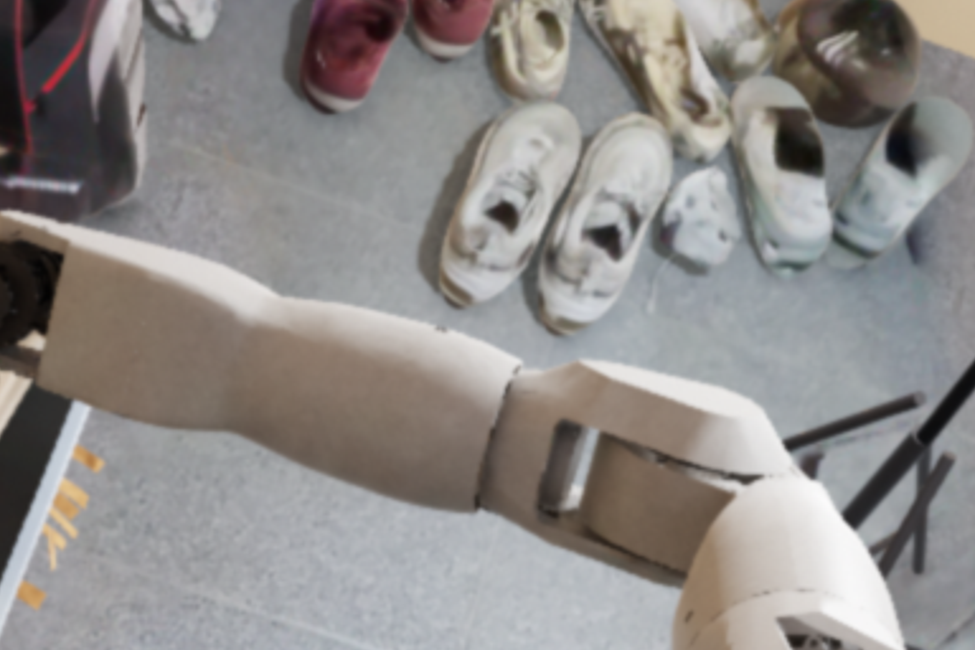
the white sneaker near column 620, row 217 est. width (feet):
0.3
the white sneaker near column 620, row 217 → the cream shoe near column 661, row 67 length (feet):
0.8
